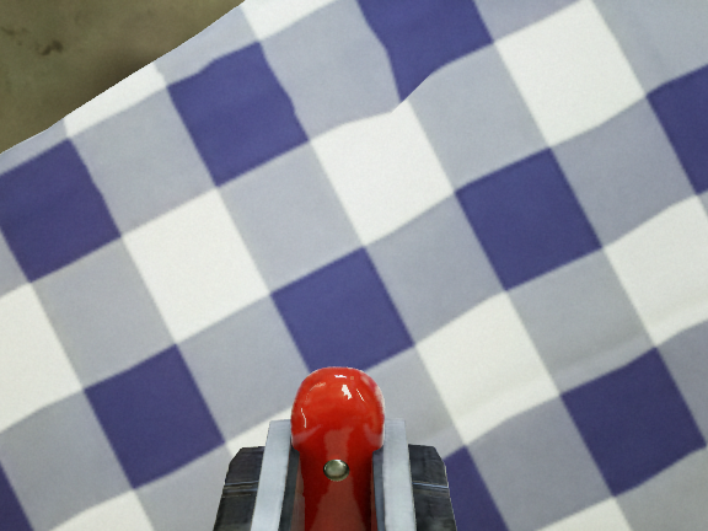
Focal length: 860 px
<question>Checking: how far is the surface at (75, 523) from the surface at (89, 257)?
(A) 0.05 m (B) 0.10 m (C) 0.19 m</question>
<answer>(B)</answer>
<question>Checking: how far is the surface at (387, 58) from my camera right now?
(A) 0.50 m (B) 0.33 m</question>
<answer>(B)</answer>
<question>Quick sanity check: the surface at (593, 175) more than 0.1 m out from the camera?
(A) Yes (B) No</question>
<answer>(A)</answer>
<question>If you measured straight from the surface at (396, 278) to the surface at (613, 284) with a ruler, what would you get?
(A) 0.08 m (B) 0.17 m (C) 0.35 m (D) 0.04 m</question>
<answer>(A)</answer>
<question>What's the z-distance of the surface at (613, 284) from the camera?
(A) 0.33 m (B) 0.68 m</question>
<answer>(A)</answer>
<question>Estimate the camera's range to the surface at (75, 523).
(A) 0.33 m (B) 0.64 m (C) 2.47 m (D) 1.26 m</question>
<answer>(A)</answer>
